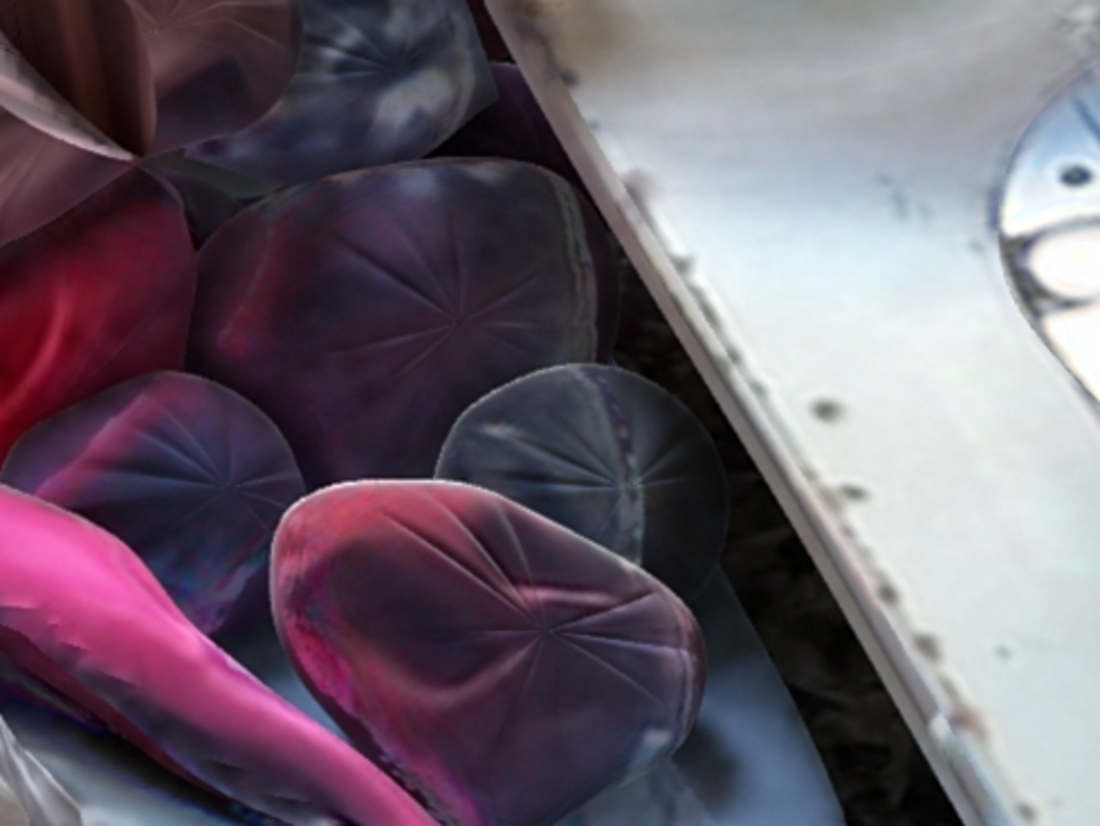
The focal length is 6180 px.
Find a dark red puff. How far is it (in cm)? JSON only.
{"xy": [486, 593], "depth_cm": 61.1}
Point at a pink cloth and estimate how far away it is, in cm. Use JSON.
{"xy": [138, 649], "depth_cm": 61.4}
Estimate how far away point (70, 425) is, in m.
0.64
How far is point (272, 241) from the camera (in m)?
0.66
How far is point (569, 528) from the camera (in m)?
0.64
